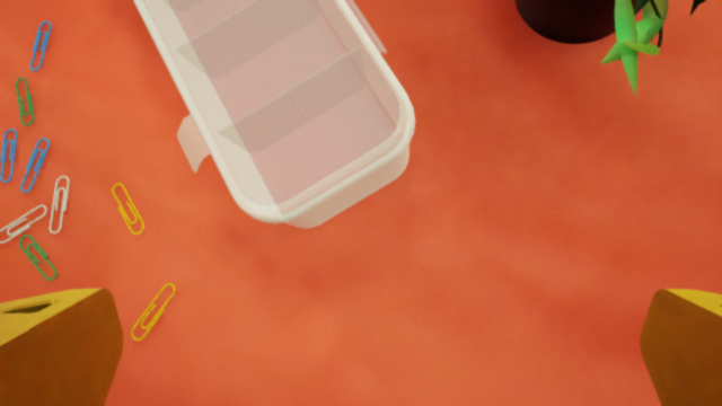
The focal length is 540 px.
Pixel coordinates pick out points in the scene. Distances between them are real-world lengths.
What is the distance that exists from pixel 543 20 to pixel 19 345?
265mm

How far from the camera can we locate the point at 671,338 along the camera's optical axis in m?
0.09

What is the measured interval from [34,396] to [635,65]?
0.14 meters

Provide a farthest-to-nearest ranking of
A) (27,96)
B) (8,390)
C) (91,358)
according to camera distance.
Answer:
(27,96), (91,358), (8,390)

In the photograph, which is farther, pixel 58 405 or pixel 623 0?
pixel 623 0

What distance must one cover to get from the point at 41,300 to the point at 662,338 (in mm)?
103

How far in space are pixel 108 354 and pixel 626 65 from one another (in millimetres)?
131

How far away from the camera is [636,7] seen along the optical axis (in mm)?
133

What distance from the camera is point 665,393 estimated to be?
3.61 inches

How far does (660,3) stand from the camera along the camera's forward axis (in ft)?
0.47

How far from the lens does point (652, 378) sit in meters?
0.10

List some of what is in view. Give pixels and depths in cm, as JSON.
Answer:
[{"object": "clear compartment box", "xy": [323, 100], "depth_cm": 23.0}, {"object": "blue paper clip", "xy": [47, 34], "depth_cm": 34.4}]

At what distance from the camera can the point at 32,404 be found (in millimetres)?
74

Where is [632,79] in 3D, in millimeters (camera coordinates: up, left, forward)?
(31, -67, 134)

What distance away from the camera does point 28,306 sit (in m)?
0.08

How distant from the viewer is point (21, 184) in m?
0.32

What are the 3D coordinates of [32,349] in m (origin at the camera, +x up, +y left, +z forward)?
(-0.020, 0.045, 0.073)

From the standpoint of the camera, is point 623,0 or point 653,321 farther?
point 623,0
